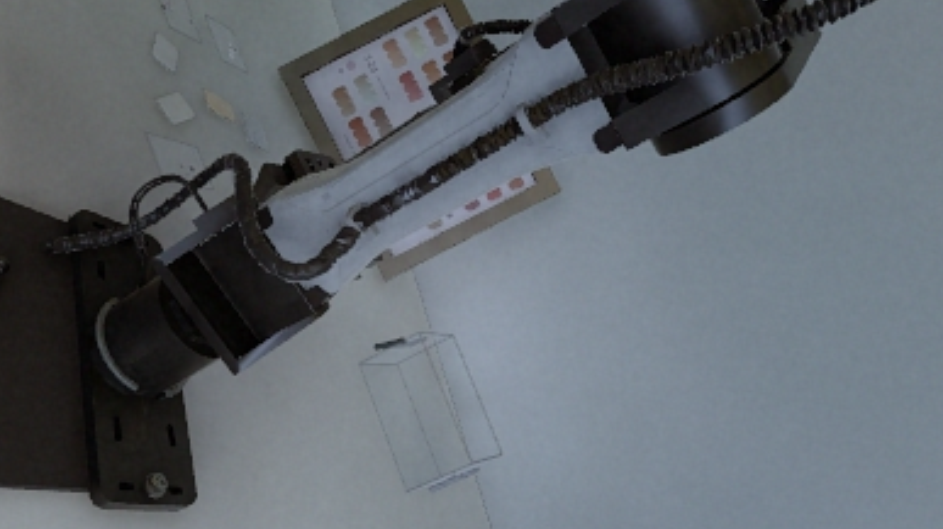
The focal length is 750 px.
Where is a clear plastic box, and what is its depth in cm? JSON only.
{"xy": [415, 410], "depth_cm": 70.9}
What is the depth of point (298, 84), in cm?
87.2
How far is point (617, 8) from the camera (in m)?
0.300
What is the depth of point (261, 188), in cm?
61.0
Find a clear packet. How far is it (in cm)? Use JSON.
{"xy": [215, 28], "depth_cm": 79.4}
